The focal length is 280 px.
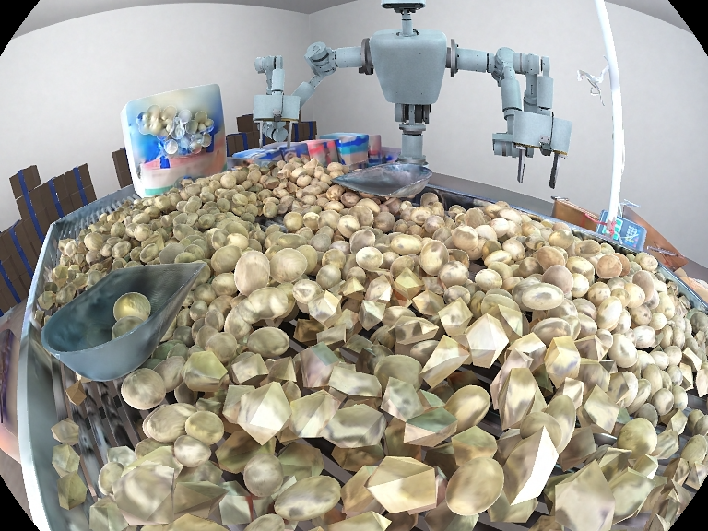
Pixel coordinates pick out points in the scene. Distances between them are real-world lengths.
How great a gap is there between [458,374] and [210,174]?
1.293 metres

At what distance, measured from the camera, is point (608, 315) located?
24.1cm

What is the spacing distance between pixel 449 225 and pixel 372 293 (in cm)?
28.7

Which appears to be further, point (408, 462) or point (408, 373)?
point (408, 373)

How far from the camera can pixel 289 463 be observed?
0.201 m

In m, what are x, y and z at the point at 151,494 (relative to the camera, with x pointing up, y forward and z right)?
(-0.151, 0.108, -0.133)

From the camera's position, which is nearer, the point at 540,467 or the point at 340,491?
the point at 540,467

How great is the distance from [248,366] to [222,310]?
137mm

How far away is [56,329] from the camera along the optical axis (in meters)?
0.192

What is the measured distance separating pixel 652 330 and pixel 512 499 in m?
0.385

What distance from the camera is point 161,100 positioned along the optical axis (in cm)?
81.6

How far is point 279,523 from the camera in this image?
130 millimetres

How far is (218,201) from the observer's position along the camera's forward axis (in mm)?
654

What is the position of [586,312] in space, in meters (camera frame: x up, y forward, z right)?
(-0.060, 0.277, 0.302)

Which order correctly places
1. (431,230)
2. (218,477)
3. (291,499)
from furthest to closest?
1. (431,230)
2. (218,477)
3. (291,499)

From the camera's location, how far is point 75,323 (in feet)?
0.751

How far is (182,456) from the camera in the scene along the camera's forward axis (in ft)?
0.496
